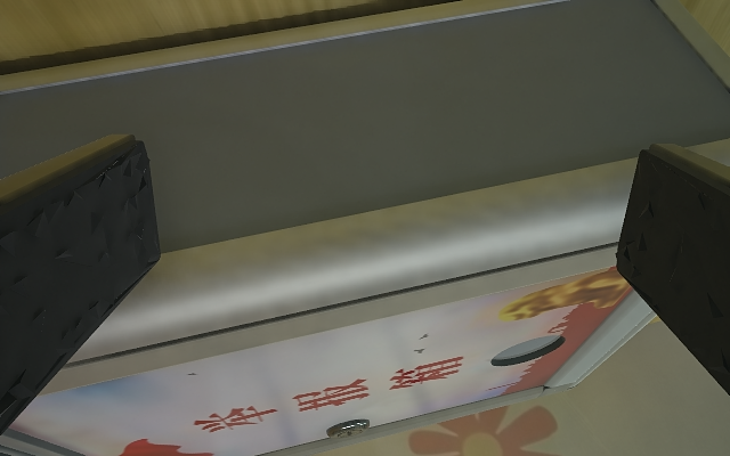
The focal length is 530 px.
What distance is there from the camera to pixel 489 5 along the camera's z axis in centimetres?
17.4

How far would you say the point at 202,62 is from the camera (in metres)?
0.163

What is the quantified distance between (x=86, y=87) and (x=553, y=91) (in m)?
0.137

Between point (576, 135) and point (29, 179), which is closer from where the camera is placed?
point (29, 179)

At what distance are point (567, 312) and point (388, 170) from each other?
0.096 meters

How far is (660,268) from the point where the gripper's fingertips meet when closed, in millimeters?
44

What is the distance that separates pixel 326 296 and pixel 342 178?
31 millimetres

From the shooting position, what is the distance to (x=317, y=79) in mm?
158

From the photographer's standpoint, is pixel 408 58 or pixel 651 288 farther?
pixel 408 58

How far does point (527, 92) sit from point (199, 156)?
94mm

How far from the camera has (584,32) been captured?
0.549 ft

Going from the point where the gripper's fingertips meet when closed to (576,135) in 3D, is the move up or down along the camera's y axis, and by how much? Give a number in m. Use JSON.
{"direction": "up", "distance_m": 0.021}

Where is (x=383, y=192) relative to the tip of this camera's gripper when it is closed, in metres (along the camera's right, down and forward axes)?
(0.001, -0.005, 0.042)

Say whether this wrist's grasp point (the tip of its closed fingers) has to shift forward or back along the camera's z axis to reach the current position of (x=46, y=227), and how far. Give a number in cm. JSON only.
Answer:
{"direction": "back", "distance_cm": 3.0}

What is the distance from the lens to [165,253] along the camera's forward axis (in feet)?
0.411

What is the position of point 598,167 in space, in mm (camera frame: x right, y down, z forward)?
(60, -16, 137)

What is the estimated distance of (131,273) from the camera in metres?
0.086

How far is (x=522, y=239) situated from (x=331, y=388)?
10.4 cm

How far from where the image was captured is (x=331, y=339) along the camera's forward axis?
159 millimetres

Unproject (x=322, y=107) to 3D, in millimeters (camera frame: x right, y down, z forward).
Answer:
(-12, -34, 151)

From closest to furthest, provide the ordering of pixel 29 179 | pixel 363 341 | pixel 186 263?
pixel 29 179
pixel 186 263
pixel 363 341

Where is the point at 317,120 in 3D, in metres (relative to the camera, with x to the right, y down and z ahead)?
(-0.013, -0.030, 0.149)

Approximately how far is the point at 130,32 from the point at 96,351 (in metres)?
0.100

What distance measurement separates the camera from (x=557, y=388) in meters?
0.289

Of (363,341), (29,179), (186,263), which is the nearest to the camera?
(29,179)

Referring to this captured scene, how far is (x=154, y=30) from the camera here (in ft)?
0.553
